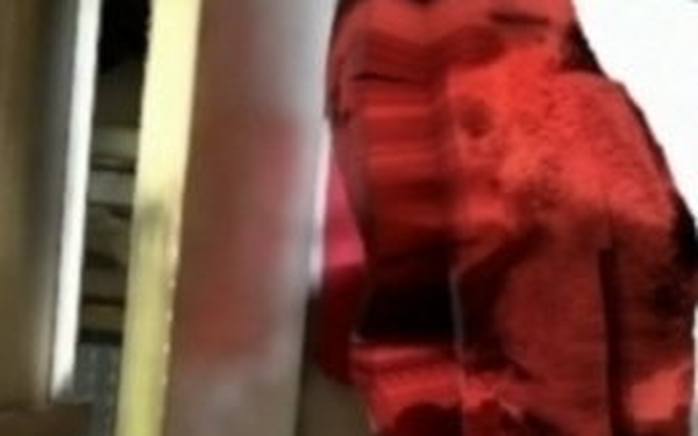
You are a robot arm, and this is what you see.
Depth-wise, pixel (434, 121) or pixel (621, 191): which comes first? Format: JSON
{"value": "pixel (621, 191)"}

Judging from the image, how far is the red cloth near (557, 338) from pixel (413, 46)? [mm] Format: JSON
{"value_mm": 129}

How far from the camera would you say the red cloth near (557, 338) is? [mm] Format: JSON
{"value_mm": 205}

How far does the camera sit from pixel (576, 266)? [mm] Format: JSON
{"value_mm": 212}

